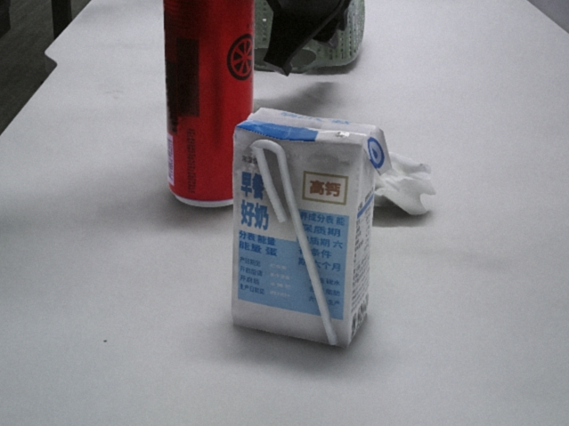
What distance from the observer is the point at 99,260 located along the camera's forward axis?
54.4cm

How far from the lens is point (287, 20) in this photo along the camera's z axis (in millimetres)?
799

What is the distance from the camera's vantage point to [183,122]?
59.2 centimetres

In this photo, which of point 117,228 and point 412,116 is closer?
point 117,228

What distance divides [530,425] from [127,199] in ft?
1.052

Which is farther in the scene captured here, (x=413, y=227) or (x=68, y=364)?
(x=413, y=227)

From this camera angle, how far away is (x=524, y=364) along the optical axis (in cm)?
45.4

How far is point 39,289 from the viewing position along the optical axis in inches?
20.09

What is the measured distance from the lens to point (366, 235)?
458 mm

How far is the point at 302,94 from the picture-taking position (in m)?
0.859

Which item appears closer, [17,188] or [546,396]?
[546,396]

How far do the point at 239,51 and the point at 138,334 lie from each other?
0.199 meters

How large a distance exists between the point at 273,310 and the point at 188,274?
0.081 metres

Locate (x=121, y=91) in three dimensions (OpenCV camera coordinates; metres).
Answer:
(-0.148, -0.111, 0.853)

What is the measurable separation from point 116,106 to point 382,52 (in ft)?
1.094

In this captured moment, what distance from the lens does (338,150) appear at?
1.397 ft

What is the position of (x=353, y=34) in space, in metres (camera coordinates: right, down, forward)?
(0.069, -0.179, 0.931)

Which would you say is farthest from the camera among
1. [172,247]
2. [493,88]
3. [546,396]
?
[493,88]

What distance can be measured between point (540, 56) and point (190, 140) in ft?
1.819

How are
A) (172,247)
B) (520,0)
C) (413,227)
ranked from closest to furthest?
1. (172,247)
2. (413,227)
3. (520,0)

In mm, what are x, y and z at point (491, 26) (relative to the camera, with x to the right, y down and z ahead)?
(256, -231, 1148)

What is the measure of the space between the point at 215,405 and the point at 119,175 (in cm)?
28.5

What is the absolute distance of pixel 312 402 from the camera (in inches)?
16.57
